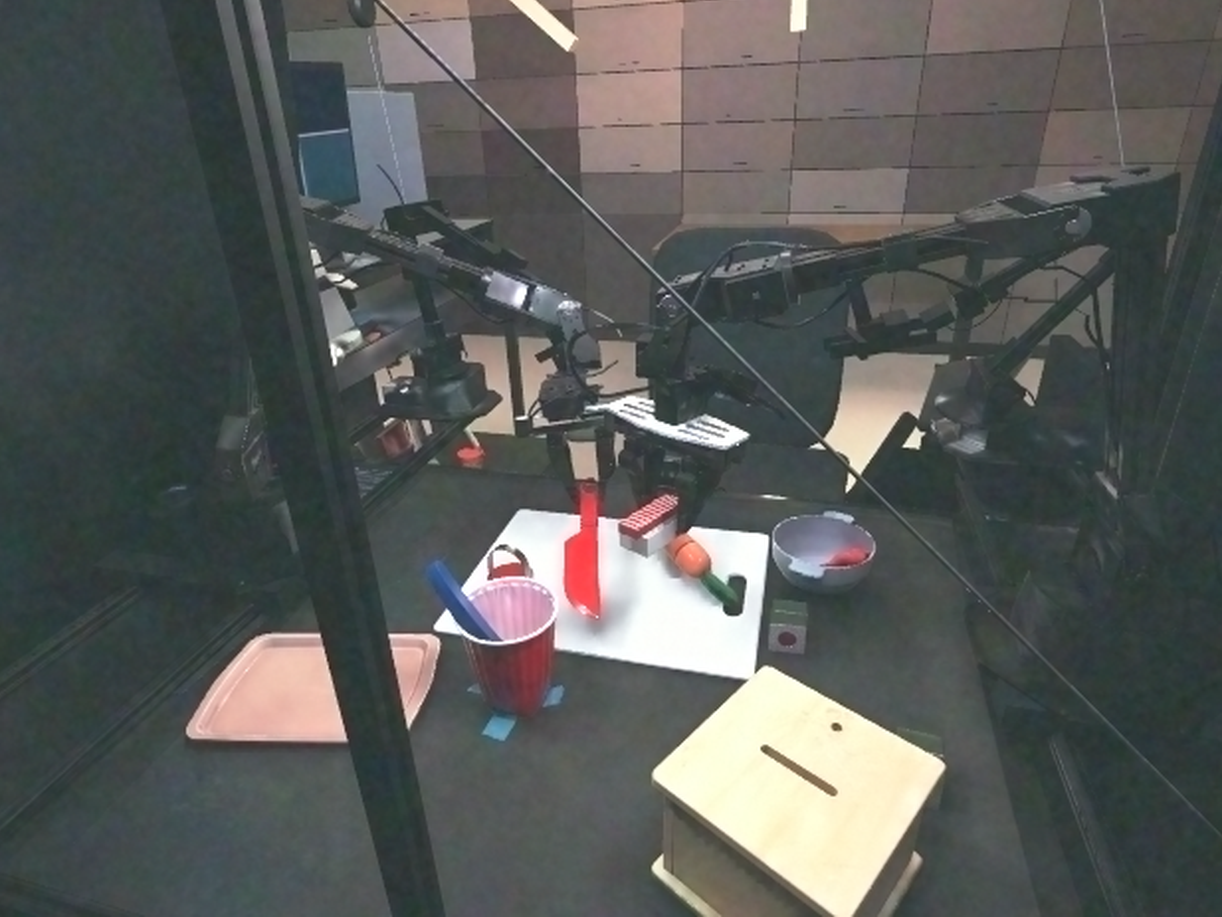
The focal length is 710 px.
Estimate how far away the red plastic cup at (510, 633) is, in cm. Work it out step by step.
Real size ≈ 13.5 cm
Edges: (499, 578), (528, 716)
Size in pixels = √((528 - 499)² + (716 - 578)²) = 141 px
Distance = focal length × real size / size in pixels = 710 × 13.5 / 141 = 68.0 cm
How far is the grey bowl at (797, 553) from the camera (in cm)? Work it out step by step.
Real size ≈ 12.5 cm
Edges: (772, 553), (874, 553)
Size in pixels = 874 - 772 = 102 px
Distance = focal length × real size / size in pixels = 710 × 12.5 / 102 = 87.0 cm
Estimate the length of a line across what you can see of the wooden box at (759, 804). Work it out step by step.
Real size ≈ 20.6 cm
Edges: (669, 755), (909, 887)
Size in pixels = √((909 - 669)² + (887 - 755)²) = 274 px
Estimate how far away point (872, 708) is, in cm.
68.6
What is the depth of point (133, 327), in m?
0.93
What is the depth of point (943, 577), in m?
0.87
